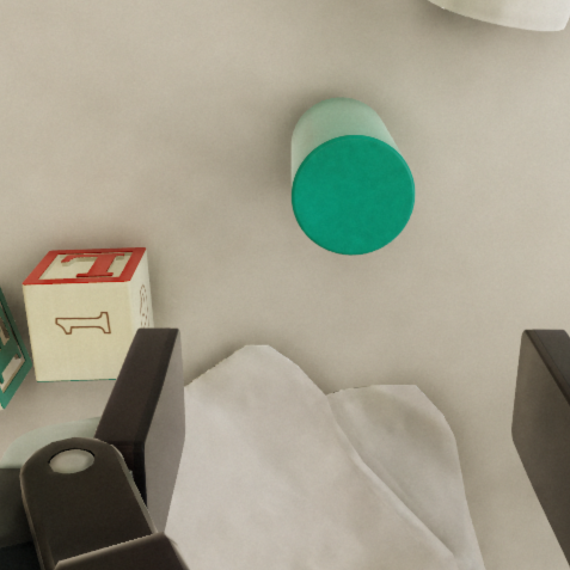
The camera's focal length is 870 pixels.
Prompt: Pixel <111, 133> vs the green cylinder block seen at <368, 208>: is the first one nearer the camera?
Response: No.

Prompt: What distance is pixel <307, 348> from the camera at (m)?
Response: 0.276 m.

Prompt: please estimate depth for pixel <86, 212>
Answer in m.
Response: 0.261 m.

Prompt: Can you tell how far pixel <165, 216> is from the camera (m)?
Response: 0.261 m.

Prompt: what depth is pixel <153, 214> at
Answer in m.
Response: 0.261 m.

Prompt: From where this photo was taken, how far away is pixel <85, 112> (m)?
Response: 0.250 m.

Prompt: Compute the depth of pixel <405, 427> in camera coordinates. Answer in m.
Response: 0.282 m.

